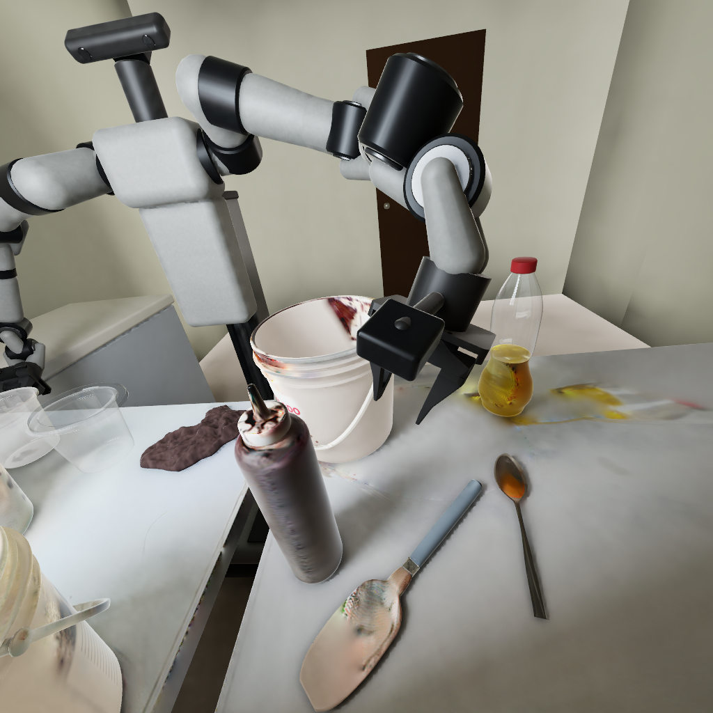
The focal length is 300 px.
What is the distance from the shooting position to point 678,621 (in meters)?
0.254

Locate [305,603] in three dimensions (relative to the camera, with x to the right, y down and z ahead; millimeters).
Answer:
(-51, 246, 300)

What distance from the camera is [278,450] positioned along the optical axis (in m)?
0.220

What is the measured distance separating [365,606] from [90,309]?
173.7 centimetres

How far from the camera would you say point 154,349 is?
1.378m

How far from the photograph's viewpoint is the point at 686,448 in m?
0.389

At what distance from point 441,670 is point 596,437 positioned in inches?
13.71

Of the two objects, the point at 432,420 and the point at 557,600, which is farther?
the point at 432,420

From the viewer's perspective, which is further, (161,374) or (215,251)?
(161,374)

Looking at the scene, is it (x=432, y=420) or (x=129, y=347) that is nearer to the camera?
(x=432, y=420)

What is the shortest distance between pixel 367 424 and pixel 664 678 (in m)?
0.322

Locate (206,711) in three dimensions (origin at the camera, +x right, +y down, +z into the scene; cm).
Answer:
(-41.4, 98.0, 83.0)

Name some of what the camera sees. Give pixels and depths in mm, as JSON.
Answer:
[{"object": "spatula spoon", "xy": [365, 629], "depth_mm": 273}, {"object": "metal spoon", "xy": [515, 476], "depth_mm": 381}]

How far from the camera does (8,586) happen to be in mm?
185

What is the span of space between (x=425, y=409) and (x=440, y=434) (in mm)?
213

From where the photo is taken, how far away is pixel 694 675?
0.228 metres

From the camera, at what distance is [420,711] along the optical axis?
0.231 metres

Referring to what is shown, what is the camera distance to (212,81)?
1.470 feet
